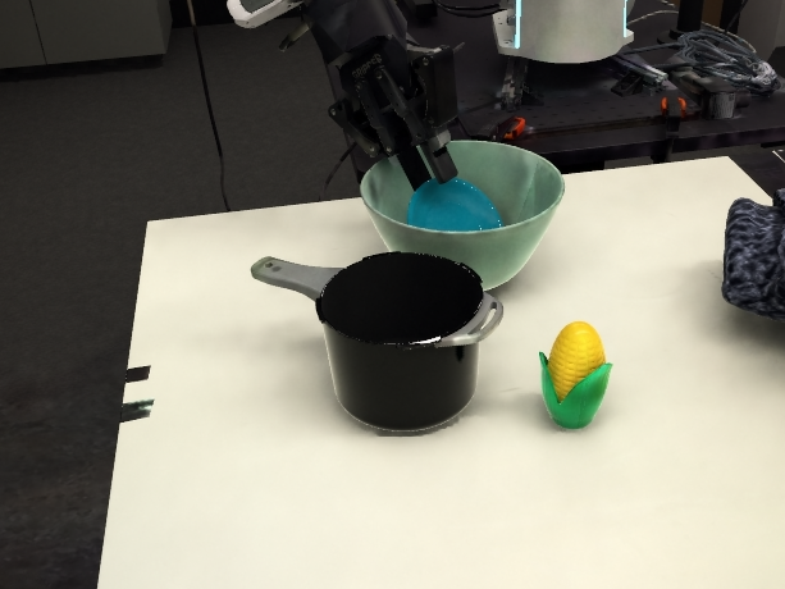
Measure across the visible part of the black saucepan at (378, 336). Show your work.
True size ≈ 13.0 cm
Endpoints: (375, 254), (382, 428)
Apparent size = sqrt((382 - 375)^2 + (428 - 254)^2) = 174 px
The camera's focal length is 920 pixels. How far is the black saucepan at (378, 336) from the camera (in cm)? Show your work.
Depth = focal length * true size / apparent size = 920 * 13.0 / 174 = 68.7 cm
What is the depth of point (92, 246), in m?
2.447
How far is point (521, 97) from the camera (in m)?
1.197
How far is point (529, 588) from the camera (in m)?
0.521
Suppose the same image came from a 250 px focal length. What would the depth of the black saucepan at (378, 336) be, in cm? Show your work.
Depth = focal length * true size / apparent size = 250 * 13.0 / 174 = 18.7 cm
